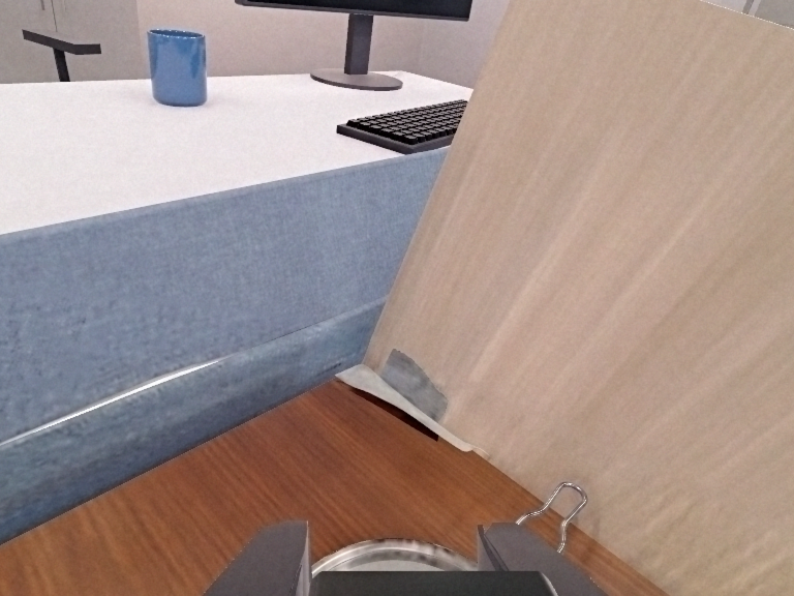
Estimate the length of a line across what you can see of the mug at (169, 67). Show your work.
Actual size: about 7.9 cm
Edge pixels: (149, 69), (206, 66)
Apparent size = sqrt((206 - 149)^2 + (69 - 66)^2) = 57 px
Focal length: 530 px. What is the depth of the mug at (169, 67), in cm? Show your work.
Depth = focal length * actual size / apparent size = 530 * 7.9 / 57 = 73.5 cm
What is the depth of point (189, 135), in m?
0.67
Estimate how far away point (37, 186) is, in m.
0.48
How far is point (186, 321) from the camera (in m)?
0.28
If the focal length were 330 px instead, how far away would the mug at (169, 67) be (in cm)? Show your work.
Depth = focal length * actual size / apparent size = 330 * 7.9 / 57 = 45.7 cm
